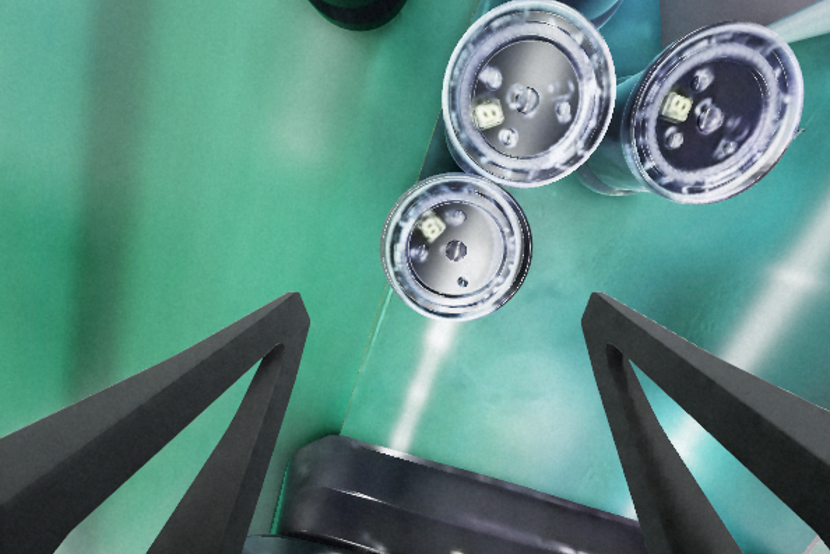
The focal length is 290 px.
- What distance is the short cylinder at (463, 256) from the robot's fingertips, in mm?
- 50 mm
- For the next grasp on pixel (207, 190), shift left or shift right?
- Left
- Are you pointing at pixel (459, 49) closely enough that the miss is under 40 mm? Yes or no?
- No
